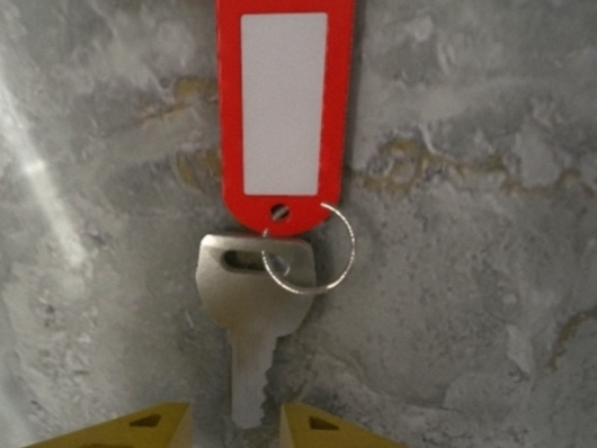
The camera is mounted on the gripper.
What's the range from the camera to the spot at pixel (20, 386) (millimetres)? 95 mm
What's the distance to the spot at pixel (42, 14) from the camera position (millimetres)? 68 mm
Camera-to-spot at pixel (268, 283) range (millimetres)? 82 mm
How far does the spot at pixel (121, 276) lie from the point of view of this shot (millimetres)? 85 mm
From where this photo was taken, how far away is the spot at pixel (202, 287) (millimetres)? 84 mm
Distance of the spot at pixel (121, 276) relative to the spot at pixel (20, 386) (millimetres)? 44 mm
